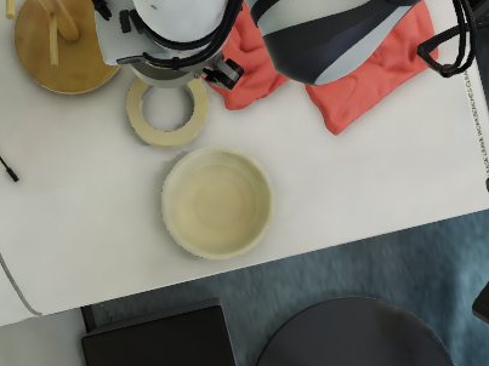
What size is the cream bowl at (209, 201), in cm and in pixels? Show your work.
True size: about 15.4 cm
Edge pixels: (177, 242), (257, 162)
Apparent size = sqrt((257 - 177)^2 + (242 - 162)^2) = 113 px
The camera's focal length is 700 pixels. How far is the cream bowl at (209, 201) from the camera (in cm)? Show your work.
Depth = focal length * true size / apparent size = 700 * 15.4 / 113 = 95.4 cm
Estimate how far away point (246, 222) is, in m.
0.979
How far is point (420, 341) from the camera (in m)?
1.727
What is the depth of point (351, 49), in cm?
54.3
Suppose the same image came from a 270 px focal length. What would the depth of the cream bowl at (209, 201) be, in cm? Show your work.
Depth = focal length * true size / apparent size = 270 * 15.4 / 113 = 36.8 cm
